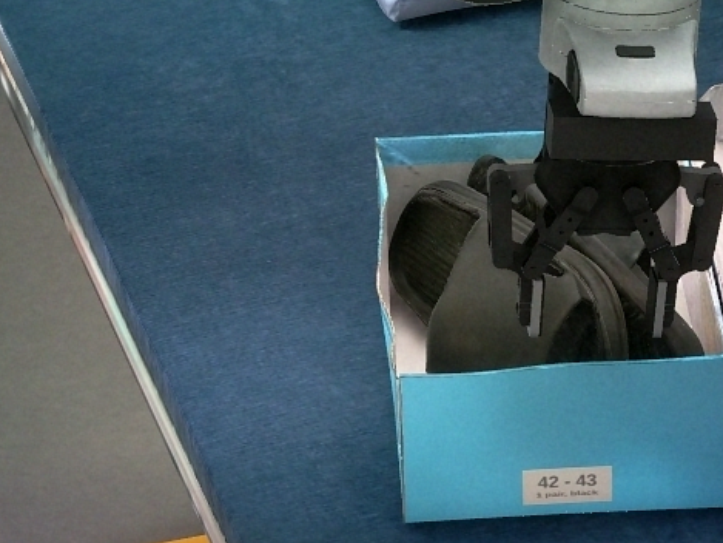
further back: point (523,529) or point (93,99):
point (93,99)
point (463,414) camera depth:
1.99 meters
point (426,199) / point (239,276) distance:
0.15 meters
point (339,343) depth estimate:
2.20 meters
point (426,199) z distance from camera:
2.21 meters
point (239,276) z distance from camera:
2.28 meters
